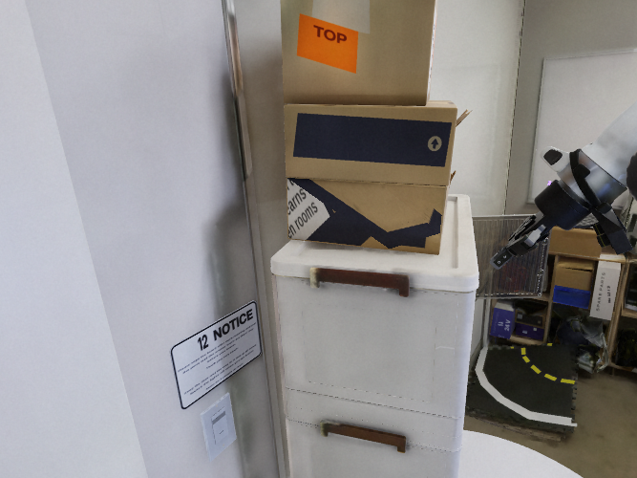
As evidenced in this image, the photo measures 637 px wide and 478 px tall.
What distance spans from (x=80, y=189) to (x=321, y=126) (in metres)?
0.33

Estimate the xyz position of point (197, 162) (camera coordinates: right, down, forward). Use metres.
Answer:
(-0.199, -0.126, 0.678)

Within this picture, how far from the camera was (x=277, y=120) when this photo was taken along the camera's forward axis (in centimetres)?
82.1

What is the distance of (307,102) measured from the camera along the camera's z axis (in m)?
0.62

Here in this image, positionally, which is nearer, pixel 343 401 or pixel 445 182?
pixel 445 182

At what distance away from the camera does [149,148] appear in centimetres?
60.6

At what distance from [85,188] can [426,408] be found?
1.841ft

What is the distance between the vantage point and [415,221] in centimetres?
60.5

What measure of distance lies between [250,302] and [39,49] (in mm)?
524

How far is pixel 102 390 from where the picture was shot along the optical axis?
44.7 cm

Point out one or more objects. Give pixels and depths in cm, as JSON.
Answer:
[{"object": "cardboard box", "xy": [354, 40], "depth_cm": 57.4}]

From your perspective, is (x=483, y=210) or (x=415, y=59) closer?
(x=415, y=59)

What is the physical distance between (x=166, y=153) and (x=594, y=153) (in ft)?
2.08

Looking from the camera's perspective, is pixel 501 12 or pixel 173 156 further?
pixel 501 12

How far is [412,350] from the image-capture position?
0.57m

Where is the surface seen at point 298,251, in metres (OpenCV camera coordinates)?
(-0.031, 0.021, 0.644)

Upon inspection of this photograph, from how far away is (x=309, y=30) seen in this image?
0.58 m

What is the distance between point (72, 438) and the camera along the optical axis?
1.398 feet
